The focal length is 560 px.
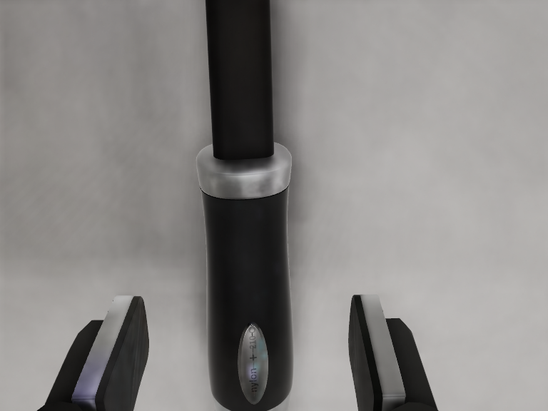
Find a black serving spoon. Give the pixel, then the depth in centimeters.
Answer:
(257,363), 17.5 centimeters

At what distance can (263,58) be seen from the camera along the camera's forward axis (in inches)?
5.14

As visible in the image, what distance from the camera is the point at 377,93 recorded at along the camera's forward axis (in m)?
0.161

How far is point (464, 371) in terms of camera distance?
21.4 cm

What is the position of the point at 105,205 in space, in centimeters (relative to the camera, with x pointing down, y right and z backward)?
(0.0, -5.4, -17.9)

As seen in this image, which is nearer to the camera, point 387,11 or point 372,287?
point 387,11

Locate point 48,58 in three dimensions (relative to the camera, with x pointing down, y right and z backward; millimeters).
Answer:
(-41, -63, -156)

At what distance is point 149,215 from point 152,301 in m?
0.035

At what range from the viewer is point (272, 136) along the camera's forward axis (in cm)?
14.4

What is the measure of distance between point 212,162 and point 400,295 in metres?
0.091

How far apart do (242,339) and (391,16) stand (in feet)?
0.333

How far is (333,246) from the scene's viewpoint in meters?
0.187

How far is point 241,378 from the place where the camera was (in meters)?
0.179

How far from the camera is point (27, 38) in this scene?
15.4 centimetres

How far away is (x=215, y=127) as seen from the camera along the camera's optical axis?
140 mm

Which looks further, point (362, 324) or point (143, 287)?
point (143, 287)

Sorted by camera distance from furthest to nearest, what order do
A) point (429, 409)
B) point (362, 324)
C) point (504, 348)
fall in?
point (504, 348)
point (362, 324)
point (429, 409)

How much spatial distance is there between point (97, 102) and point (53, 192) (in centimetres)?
3.5
